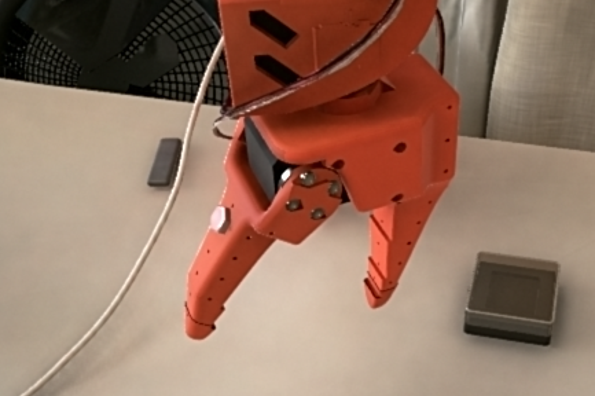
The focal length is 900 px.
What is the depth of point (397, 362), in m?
0.427
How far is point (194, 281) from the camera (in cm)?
31.7
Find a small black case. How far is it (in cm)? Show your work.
Pixel: (500, 305)
Edge pixels: (467, 292), (556, 304)
Size in pixels = √((556 − 467)² + (304 − 292)²) = 90 px
Physical size ≈ 4.2 cm
Distance from the camera = focal length × physical size ÷ size in pixels = 900 × 4.2 ÷ 90 = 42.0 cm
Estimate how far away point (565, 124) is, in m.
1.137
